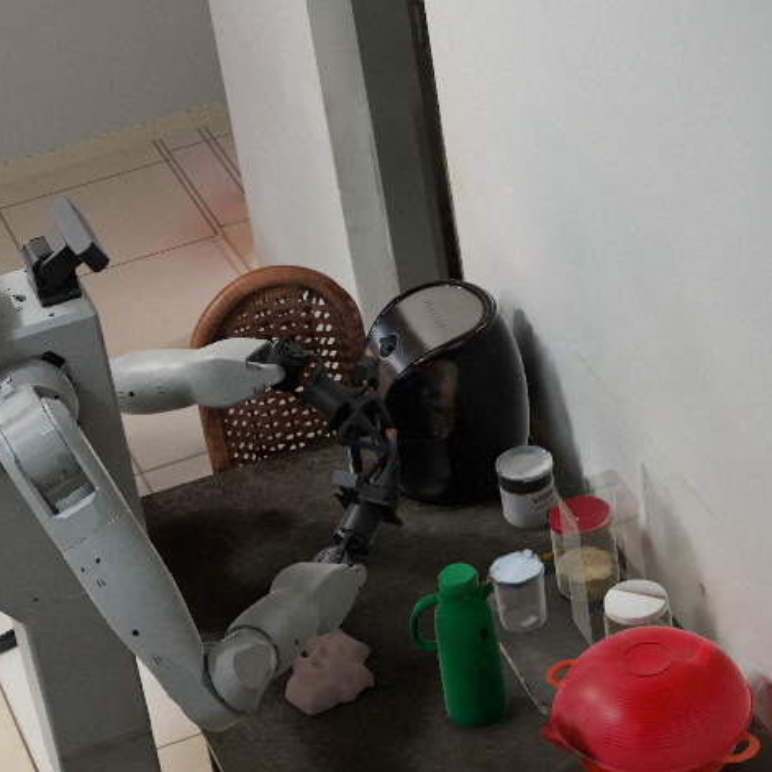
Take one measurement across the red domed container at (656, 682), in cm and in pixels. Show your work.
Actual size ≈ 26.5 cm
Opposite edges: (572, 666), (737, 741)
Size in the image = sqrt((737 - 572)^2 + (741 - 666)^2) = 181 px
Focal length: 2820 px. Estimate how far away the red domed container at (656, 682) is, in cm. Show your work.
Depth = focal length * actual size / size in the image = 2820 * 26.5 / 181 = 412.9 cm
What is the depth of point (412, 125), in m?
5.822
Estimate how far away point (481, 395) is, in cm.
472.8
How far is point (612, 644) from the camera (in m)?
4.143
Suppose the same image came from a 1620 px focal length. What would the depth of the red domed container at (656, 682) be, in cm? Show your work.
Depth = focal length * actual size / size in the image = 1620 * 26.5 / 181 = 237.2 cm
